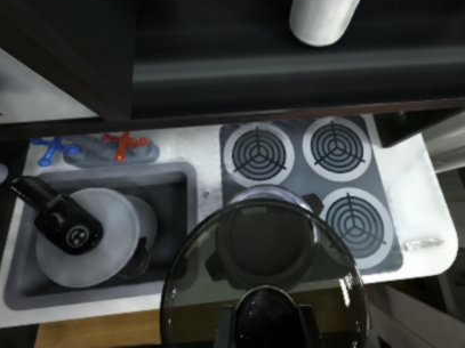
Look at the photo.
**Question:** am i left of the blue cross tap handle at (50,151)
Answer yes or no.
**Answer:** no

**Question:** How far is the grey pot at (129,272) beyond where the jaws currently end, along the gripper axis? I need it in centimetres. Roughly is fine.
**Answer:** 13 centimetres

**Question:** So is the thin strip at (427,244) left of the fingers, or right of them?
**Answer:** right

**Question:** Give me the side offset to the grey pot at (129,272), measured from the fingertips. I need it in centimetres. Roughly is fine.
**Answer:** 17 centimetres left

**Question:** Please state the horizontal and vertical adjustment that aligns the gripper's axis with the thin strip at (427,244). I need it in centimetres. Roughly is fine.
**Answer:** 25 centimetres right; 10 centimetres down

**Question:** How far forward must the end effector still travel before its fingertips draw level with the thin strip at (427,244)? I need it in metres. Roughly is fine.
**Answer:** 0.16 metres

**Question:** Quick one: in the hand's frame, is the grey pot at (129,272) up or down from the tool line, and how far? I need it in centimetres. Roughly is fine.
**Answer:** 12 centimetres down

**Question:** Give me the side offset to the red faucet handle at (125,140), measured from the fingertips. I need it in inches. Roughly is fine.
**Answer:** 7 inches left

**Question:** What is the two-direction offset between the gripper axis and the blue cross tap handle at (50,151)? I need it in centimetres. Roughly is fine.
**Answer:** 27 centimetres left; 4 centimetres up

